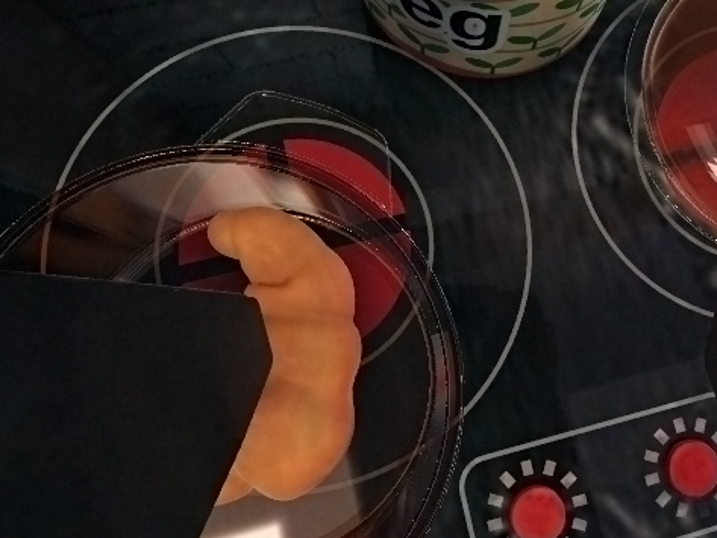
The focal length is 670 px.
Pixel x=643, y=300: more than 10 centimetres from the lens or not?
yep
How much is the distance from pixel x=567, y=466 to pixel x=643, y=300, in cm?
My estimate is 4.2 centimetres.
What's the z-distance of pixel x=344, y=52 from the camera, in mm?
It's roughly 163 millimetres from the lens.
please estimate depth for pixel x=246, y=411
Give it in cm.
About 8.8 centimetres.
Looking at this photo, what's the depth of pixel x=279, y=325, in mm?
Estimated at 133 millimetres.
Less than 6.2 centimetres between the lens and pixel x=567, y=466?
nope
